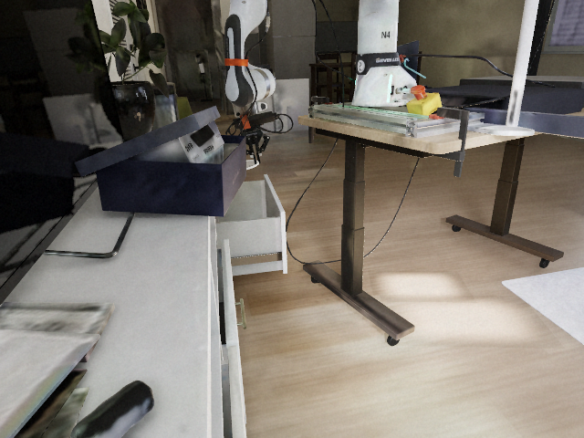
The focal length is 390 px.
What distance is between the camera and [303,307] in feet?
5.049

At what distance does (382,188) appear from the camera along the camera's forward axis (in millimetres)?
2822

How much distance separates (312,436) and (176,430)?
2.546ft

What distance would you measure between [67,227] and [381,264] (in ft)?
4.491

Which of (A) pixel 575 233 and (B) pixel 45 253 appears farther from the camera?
(A) pixel 575 233

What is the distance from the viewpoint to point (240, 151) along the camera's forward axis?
38.99 inches

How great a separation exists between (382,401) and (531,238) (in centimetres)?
140.1

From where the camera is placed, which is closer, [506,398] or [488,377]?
[506,398]

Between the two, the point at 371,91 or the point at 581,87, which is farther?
the point at 581,87

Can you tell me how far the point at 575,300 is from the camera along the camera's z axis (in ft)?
4.995

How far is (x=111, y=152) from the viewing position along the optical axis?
79.7cm

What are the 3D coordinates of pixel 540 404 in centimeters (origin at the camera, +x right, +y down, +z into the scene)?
(69.6, 52.0, 109.5)

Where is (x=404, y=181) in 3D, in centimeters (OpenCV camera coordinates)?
(85.3, -28.7, 296.1)

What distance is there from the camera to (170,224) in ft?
2.640

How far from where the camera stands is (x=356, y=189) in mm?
1300

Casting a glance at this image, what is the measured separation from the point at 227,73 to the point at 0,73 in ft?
2.365

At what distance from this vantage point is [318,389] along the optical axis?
1.168m
